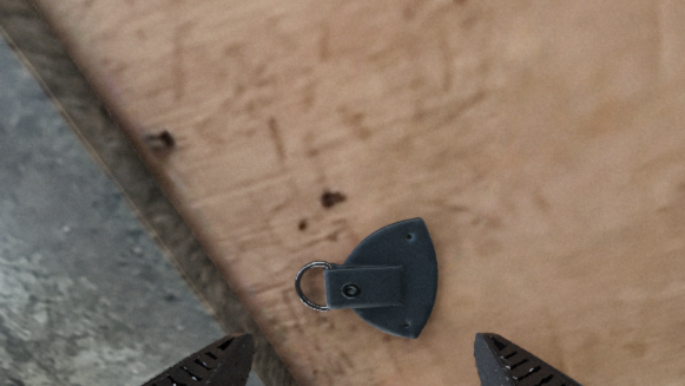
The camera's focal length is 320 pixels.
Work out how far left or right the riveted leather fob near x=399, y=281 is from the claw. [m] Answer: 0.012 meters to the right
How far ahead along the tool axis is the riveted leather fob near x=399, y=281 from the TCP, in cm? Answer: 1.7 centimeters
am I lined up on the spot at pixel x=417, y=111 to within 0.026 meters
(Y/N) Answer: N
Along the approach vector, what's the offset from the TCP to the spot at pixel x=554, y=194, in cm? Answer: 2.1 centimeters
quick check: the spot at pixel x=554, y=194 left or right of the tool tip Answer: right
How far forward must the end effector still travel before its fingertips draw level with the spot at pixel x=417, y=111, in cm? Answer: 2.1 centimeters
